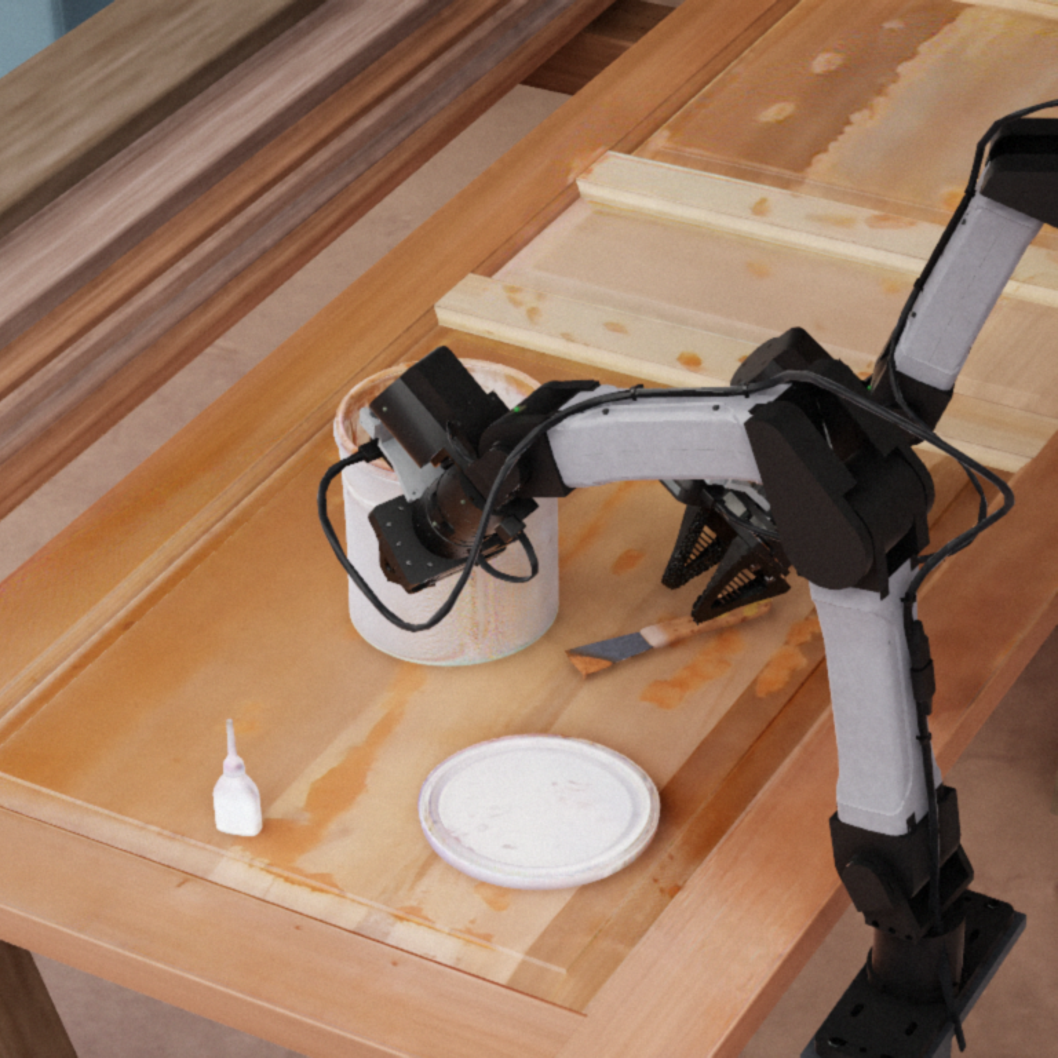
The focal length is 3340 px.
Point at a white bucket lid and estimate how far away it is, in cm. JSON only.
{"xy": [584, 825], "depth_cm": 253.1}
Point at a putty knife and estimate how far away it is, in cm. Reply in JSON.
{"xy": [588, 663], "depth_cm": 271.1}
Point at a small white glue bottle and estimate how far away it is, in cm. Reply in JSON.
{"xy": [230, 795], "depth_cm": 254.4}
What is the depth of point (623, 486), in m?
2.942
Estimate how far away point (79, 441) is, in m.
3.076
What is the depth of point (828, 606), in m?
2.185
